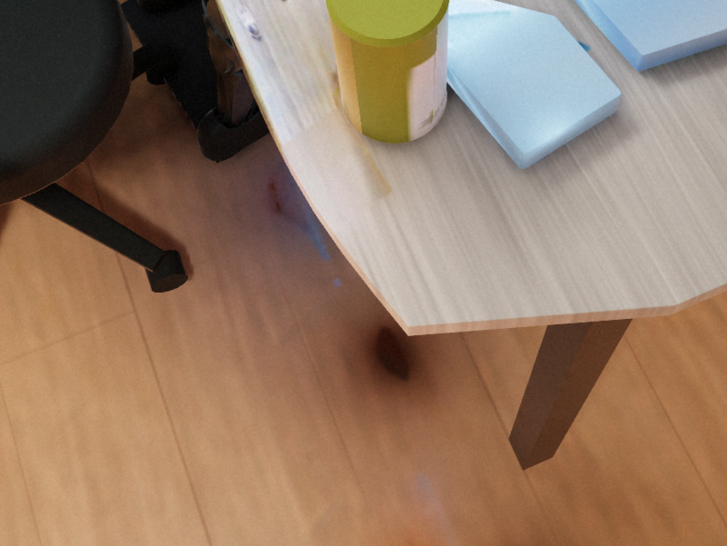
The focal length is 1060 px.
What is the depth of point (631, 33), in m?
0.65
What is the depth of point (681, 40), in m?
0.65
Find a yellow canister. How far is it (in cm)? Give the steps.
Pixel: (368, 38)
Opposite edges: (333, 43), (447, 43)
Span in pixels = 447 - 333 = 114 px
Real span ~ 6.2 cm
Distance = focal length * real span / span in pixels = 1060 * 6.2 / 114 = 57.6 cm
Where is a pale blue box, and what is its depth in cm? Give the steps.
Pixel: (555, 102)
Opposite edges: (467, 106), (562, 25)
Span in pixels = sqrt((562 - 467)**2 + (106 - 25)**2) = 125 px
Real span ~ 7.7 cm
Distance = focal length * real span / span in pixels = 1060 * 7.7 / 125 = 65.3 cm
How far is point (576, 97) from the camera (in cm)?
63.3
